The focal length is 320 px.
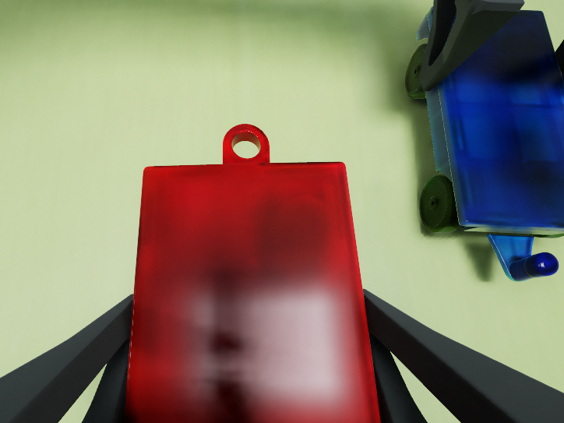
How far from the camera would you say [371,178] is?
0.766ft

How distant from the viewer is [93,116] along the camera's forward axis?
221mm

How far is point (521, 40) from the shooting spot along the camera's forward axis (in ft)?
0.751

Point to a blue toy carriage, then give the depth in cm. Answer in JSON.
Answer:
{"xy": [515, 107], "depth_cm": 21.1}

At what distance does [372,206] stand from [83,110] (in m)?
0.216

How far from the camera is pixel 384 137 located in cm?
24.5

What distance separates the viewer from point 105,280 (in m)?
0.187

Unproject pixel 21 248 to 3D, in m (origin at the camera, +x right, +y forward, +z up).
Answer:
(-0.165, 0.186, -0.024)

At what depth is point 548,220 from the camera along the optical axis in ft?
0.616

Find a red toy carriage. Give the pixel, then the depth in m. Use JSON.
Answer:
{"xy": [246, 350], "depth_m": 0.099}

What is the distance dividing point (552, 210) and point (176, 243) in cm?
19.6

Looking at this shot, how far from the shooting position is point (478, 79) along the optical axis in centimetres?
21.5

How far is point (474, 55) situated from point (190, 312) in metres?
0.230

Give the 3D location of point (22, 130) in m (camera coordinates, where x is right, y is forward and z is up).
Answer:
(-0.185, 0.211, 0.058)

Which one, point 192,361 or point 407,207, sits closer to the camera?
point 192,361

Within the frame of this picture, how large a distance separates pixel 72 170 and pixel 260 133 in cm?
15.3

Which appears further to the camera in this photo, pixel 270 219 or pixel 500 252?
pixel 500 252

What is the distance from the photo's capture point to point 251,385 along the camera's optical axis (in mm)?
96

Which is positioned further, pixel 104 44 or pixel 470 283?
pixel 104 44
